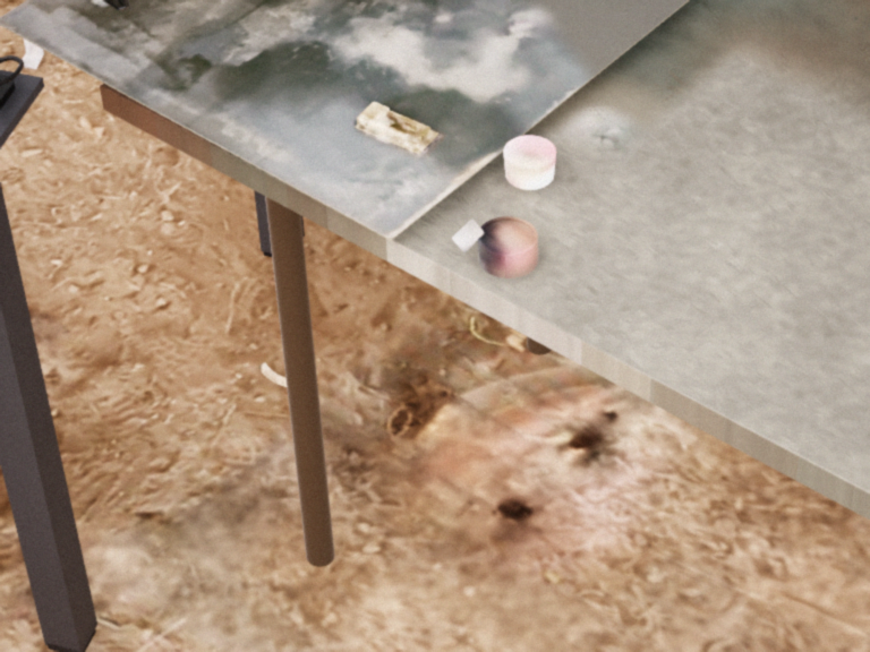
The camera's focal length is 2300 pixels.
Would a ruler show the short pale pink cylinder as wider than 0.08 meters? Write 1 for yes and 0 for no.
0
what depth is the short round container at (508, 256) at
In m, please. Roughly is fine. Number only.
2.2
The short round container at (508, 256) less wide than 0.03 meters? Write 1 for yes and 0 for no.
0
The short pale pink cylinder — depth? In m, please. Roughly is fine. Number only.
2.3
